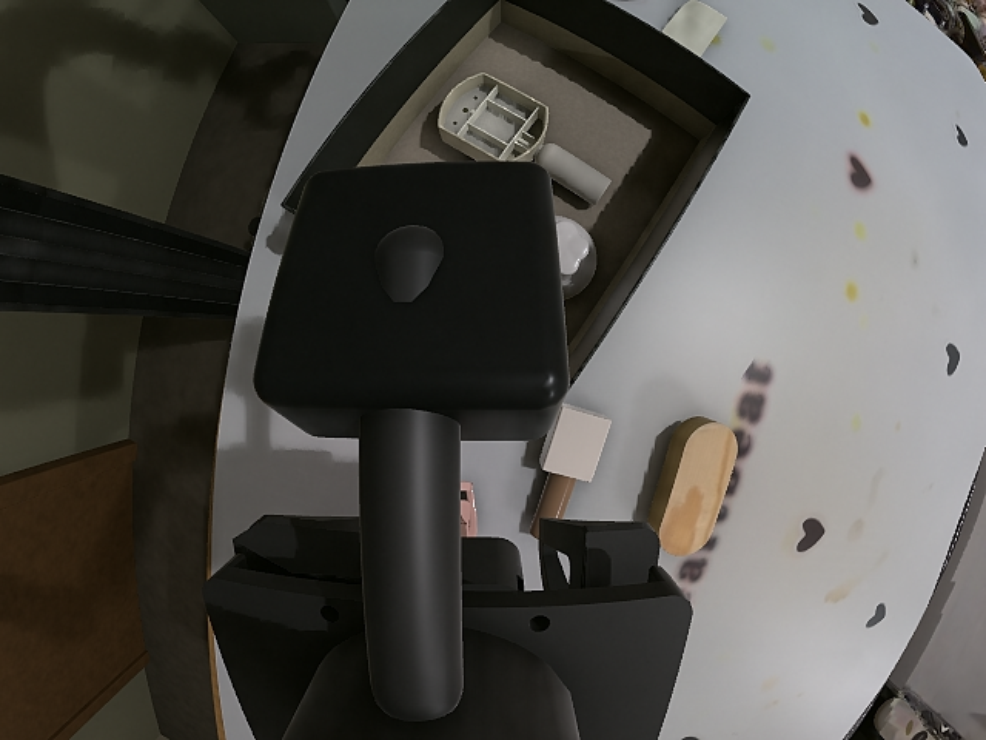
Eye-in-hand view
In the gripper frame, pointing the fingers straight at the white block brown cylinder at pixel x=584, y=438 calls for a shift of 6.3 cm to the right and 2.4 cm up.
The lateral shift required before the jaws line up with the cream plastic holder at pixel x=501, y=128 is 1.6 cm to the right.
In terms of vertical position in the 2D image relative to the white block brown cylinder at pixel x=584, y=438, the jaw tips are further down.
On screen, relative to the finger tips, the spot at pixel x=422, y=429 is higher.
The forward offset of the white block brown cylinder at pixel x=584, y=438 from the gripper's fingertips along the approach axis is 7.0 cm.
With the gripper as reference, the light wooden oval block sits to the right.
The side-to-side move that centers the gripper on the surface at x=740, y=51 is 19.9 cm to the right.
